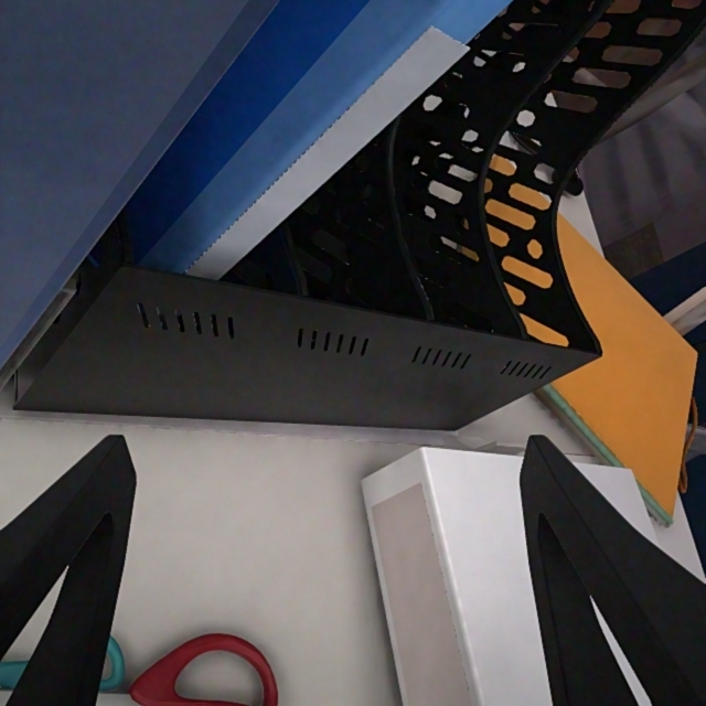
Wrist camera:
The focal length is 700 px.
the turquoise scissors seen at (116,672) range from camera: 0.316 m
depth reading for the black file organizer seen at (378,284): 0.377 m
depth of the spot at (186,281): 0.264 m
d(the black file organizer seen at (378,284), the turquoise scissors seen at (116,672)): 0.228 m
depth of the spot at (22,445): 0.334 m
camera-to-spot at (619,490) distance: 0.534 m
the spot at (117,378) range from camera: 0.327 m
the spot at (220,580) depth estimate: 0.372 m
